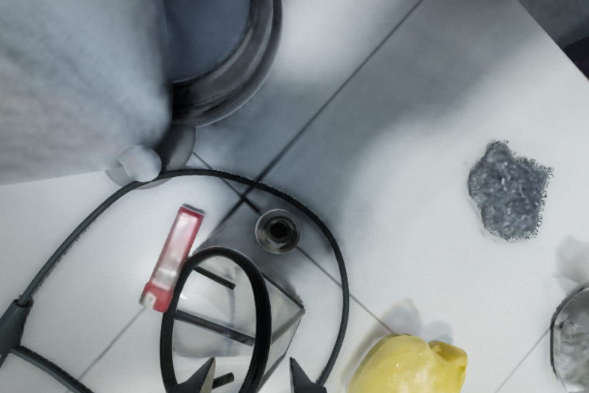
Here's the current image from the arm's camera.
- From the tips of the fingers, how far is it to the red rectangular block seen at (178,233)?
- about 13.6cm
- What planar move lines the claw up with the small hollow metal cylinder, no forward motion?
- 2.1cm right / 4.2cm up
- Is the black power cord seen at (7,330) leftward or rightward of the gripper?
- left
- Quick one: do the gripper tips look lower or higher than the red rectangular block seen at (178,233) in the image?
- lower
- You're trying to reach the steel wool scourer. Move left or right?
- right
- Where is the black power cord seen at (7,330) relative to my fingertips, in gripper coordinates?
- 19.1cm left / 2.8cm down / 8.6cm forward
